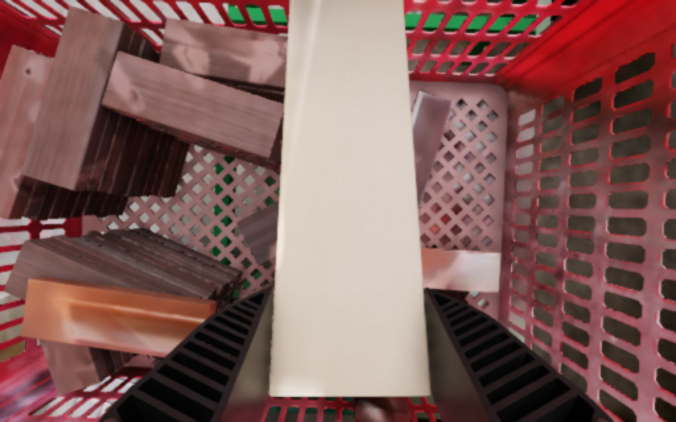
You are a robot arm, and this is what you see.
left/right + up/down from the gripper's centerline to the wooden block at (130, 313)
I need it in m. left 0.168 meters; down 0.097 meters
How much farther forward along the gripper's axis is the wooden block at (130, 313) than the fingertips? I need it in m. about 0.098 meters
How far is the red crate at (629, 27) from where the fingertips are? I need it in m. about 0.315 meters
